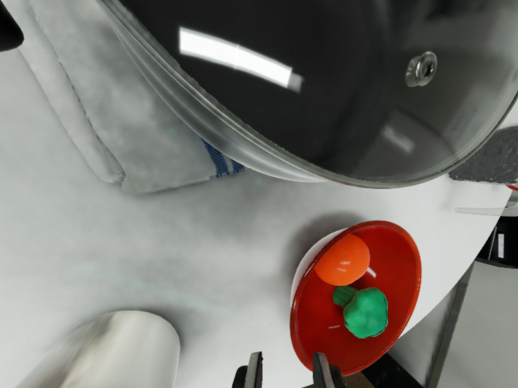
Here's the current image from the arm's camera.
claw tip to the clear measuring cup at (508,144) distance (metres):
0.32
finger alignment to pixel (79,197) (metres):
left by 0.15 / up by 0.10
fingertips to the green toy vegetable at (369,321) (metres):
0.11
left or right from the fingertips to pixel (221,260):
left
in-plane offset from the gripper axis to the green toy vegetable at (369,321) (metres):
right by 0.08 / down by 0.03
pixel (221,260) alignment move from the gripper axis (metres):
left by 0.06 / up by 0.03
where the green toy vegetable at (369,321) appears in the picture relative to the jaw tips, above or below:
above
